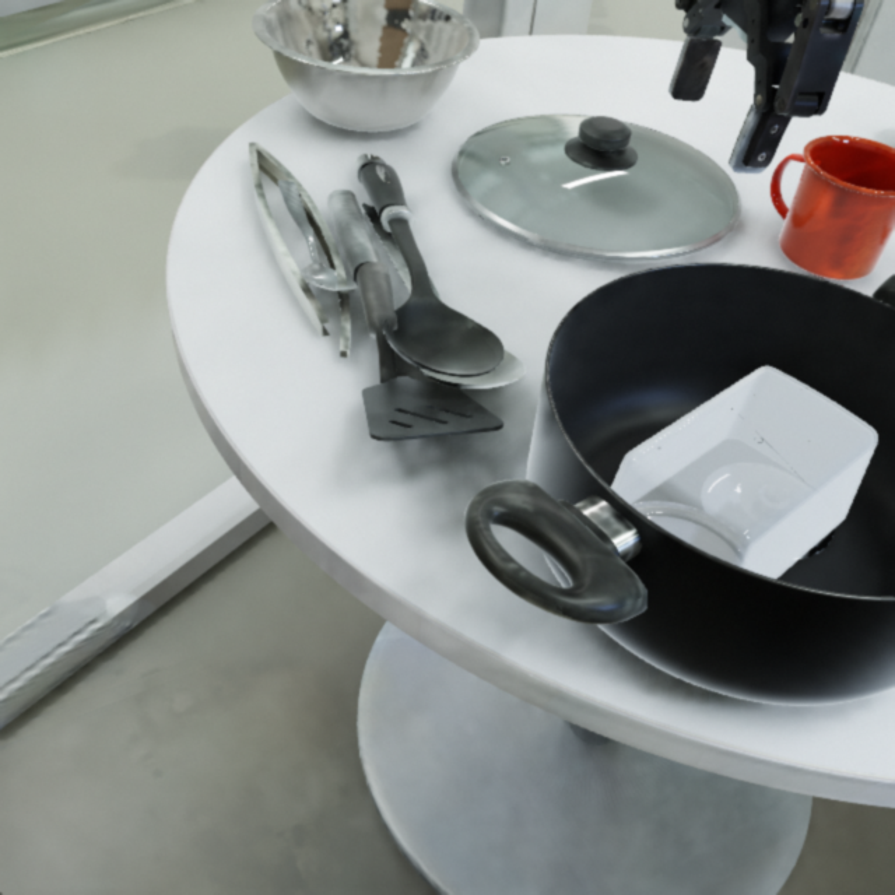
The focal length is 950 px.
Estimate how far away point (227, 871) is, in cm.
108.6
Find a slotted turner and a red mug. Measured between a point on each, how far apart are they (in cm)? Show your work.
Slotted turner: at (448, 407), depth ~ 54.9 cm
Red mug: at (849, 232), depth ~ 71.6 cm
Difference across the image ~ 33.4 cm
Depth difference = 71.6 - 54.9 = 16.7 cm
Distance = sqrt(difference across the image**2 + depth difference**2) = sqrt(33.4**2 + 16.7**2) = 37.3 cm
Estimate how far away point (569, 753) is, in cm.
120.1
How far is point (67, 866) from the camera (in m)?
1.074
